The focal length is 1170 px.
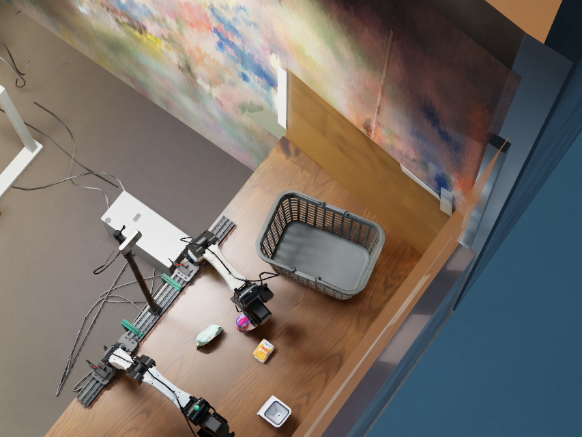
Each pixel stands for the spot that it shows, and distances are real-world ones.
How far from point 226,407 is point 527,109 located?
186.6 centimetres

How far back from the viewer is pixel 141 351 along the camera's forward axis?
4477mm

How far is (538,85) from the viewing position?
2.95 meters

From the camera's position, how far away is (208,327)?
4.50 meters

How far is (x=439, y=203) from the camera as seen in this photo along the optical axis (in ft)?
13.34

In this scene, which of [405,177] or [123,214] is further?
[123,214]

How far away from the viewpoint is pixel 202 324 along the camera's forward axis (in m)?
4.51

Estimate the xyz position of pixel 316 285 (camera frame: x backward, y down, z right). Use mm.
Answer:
(-4398, 250, 97)

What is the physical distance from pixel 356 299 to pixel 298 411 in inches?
19.23

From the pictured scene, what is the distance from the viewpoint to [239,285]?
410.4cm

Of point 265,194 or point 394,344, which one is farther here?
point 265,194

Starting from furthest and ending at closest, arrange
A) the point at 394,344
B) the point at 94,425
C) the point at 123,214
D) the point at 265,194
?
the point at 123,214
the point at 265,194
the point at 94,425
the point at 394,344

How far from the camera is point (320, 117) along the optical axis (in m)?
4.29

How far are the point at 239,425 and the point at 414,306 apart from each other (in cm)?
81.7

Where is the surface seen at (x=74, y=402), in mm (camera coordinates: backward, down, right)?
(-4417, 692, -814)

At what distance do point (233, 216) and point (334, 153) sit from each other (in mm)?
498

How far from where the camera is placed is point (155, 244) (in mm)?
5138
